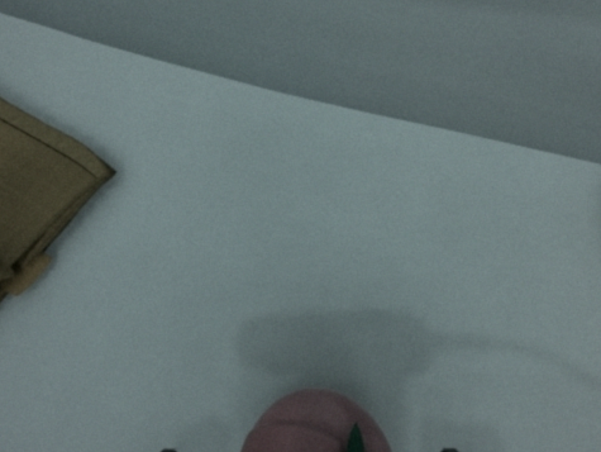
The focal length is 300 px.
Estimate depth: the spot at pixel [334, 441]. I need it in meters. 0.101 m
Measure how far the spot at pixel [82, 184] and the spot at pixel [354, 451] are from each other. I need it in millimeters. 198 mm
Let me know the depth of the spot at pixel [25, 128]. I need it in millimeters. 194 mm
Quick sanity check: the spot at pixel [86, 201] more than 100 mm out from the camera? Yep
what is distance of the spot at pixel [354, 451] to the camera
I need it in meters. 0.098 m
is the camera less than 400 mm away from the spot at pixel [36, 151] Yep
